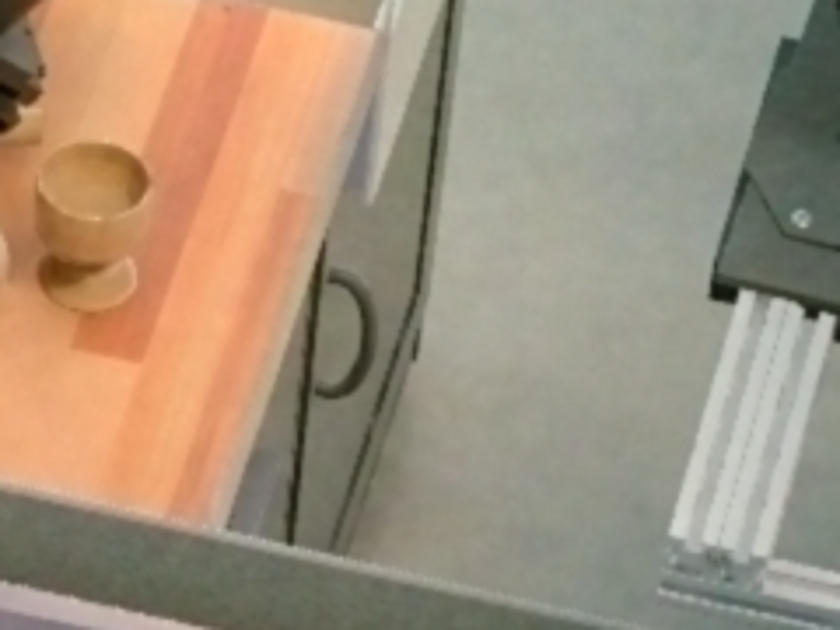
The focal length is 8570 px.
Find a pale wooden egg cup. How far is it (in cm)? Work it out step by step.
Location: (82, 246)
Edges: (94, 140), (94, 310)
Apparent size = 310 - 140 = 170 px
Physical size: about 7.0 cm
Depth = focal length * physical size / apparent size = 8570 * 7.0 / 170 = 352.9 cm
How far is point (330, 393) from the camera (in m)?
3.828
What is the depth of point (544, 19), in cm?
443.9
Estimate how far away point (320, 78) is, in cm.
362.2
